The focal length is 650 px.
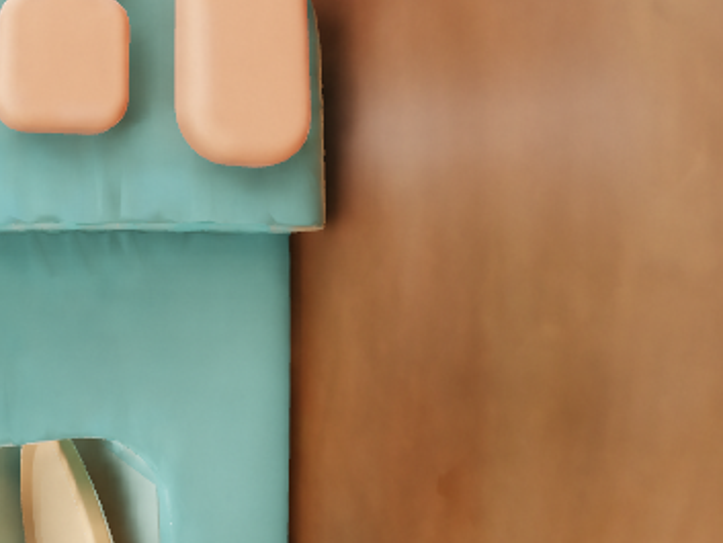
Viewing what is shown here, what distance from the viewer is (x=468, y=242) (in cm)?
8.6

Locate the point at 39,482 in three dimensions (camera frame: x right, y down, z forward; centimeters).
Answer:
(-7.8, 5.2, 14.0)

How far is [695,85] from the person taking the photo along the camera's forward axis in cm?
6.1

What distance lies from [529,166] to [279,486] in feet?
0.234

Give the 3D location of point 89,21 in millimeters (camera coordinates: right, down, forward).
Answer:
(-31, -31, 70)

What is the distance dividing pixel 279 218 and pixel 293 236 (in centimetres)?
2.4

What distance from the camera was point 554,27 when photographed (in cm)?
7.4

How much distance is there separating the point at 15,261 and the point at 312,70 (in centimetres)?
5.3

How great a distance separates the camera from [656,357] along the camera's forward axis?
6.5 centimetres

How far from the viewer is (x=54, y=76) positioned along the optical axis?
6.7 centimetres

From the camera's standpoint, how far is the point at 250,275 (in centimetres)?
10.8

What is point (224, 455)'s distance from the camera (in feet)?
0.345

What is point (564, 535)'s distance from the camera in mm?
73

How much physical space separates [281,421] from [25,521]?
9.4 cm

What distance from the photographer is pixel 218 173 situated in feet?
0.282

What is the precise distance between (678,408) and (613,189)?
24 mm

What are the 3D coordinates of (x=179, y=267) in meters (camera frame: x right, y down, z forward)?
(-0.029, -0.001, 0.100)

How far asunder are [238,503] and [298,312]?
0.035 metres
